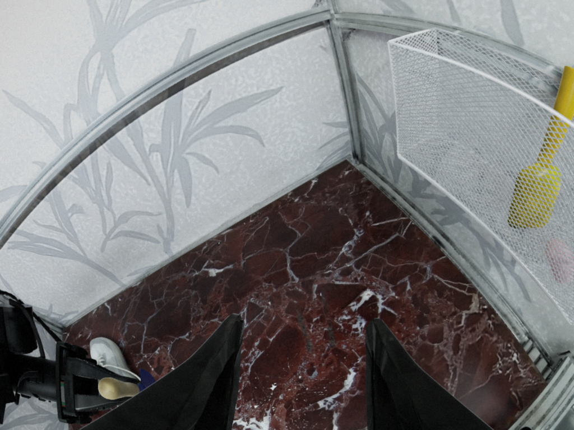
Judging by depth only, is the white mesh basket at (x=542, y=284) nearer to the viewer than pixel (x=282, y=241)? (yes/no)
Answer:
Yes.
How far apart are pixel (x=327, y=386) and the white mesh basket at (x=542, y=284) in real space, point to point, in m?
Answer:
0.349 meters.
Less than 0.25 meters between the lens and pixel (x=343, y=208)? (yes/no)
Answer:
No.
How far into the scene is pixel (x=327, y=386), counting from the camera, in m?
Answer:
0.354 meters.
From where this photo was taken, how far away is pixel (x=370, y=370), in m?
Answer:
0.084 meters.
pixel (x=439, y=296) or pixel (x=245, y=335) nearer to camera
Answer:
Pixel (x=439, y=296).
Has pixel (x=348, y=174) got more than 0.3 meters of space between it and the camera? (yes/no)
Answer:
Yes.
